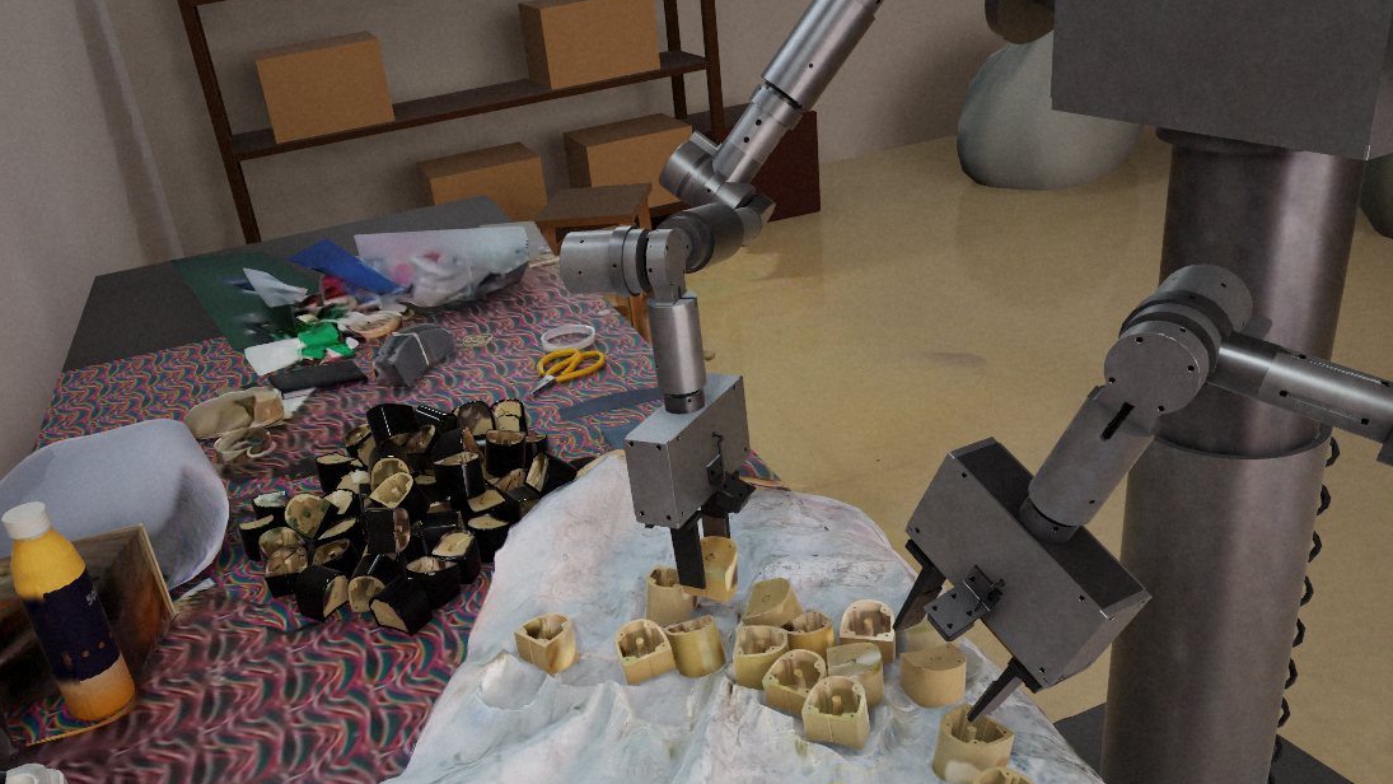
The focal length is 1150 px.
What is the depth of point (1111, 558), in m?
0.738
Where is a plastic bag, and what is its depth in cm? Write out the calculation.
Position in the image: (458, 269)
Edges: (440, 230), (445, 305)
Span in pixels = √((445 - 440)² + (305 - 230)²) = 75 px
Physical span ≈ 13.1 cm
Distance = focal length · physical span / span in pixels = 1150 · 13.1 / 75 = 200.9 cm
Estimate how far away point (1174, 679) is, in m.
1.102
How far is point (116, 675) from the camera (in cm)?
112.6
